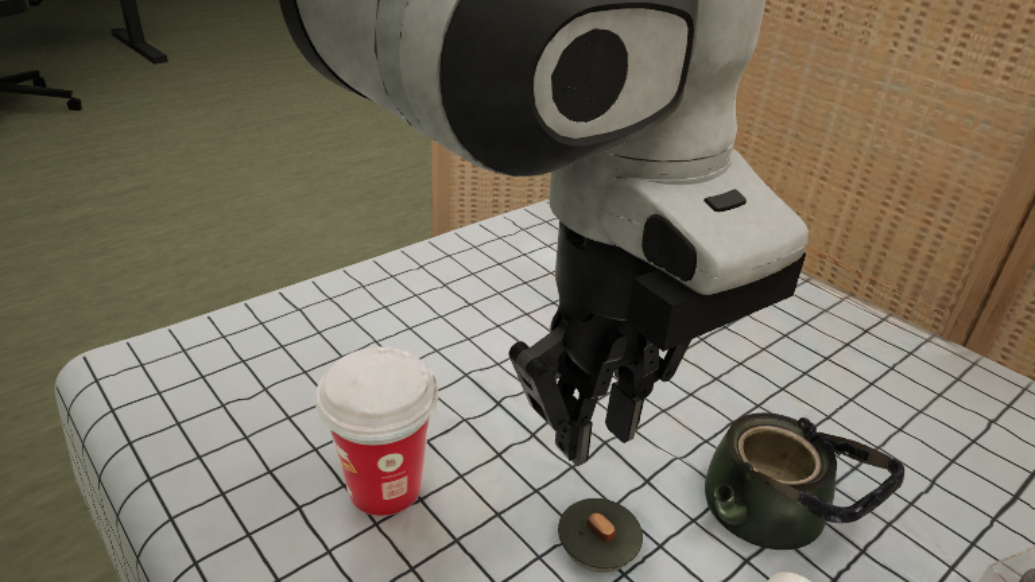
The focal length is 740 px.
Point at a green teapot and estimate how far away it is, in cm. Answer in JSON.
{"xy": [766, 480], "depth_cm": 51.5}
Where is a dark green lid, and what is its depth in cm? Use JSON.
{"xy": [592, 544], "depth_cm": 51.6}
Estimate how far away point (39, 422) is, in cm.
161.4
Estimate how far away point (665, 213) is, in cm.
32.1
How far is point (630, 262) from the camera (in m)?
0.364
